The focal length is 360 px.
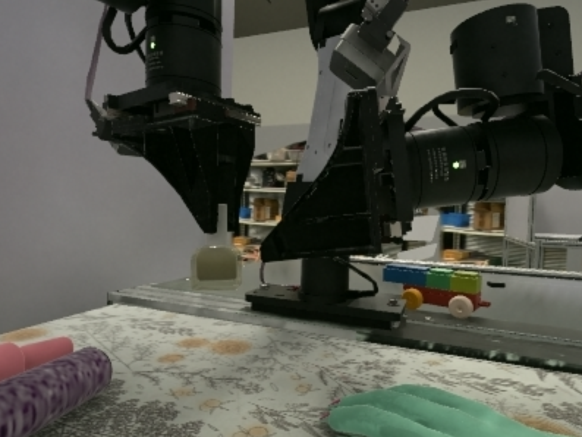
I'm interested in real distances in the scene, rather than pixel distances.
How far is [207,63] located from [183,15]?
0.120 feet

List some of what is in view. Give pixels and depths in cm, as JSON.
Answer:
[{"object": "toy cart", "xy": [422, 280], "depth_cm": 48.2}, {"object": "small nail polish bottle", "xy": [223, 263], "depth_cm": 26.6}]

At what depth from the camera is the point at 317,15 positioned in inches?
19.03

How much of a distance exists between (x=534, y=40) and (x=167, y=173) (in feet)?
0.895

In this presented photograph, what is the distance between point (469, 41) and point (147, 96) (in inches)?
8.96

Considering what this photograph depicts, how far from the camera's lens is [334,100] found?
438mm

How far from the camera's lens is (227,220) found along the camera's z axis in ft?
0.922

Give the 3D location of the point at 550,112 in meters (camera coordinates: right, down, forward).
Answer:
(0.177, -0.072, 0.237)

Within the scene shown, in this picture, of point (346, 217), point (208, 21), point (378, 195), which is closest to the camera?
point (346, 217)

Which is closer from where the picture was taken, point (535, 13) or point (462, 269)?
point (535, 13)

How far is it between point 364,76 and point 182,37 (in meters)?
0.134

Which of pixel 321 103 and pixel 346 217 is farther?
pixel 321 103

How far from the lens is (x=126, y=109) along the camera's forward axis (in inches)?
11.60

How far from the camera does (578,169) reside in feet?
0.756

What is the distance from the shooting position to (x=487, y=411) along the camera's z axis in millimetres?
179

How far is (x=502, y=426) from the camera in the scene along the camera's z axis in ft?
0.544

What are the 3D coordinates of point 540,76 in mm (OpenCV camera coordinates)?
(159, -90, 222)

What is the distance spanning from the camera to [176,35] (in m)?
0.267
